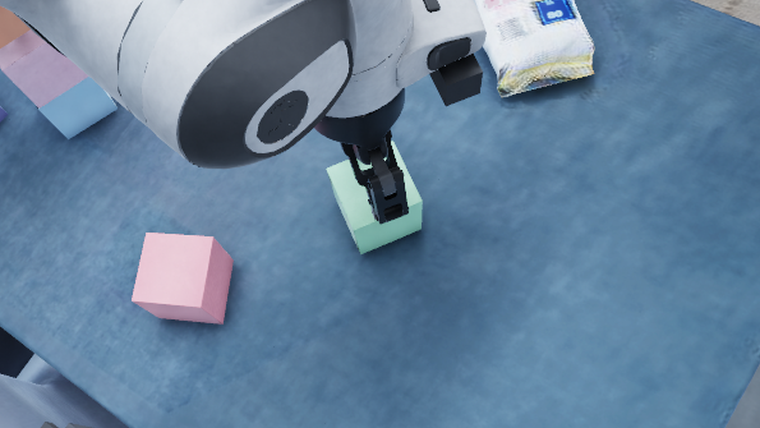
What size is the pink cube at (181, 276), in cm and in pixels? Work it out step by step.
Real size ≈ 9.6 cm
Edges: (138, 269), (229, 284)
Apparent size = √((229 − 138)² + (284 − 269)²) = 92 px
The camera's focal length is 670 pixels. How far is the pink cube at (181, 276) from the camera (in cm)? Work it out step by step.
Distance = focal length × real size / apparent size = 670 × 9.6 / 92 = 69.9 cm
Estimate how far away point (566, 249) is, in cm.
65.5
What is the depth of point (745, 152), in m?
0.659
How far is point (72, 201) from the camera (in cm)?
76.4
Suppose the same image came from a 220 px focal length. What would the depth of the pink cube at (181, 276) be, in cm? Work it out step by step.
Distance = focal length × real size / apparent size = 220 × 9.6 / 92 = 23.0 cm
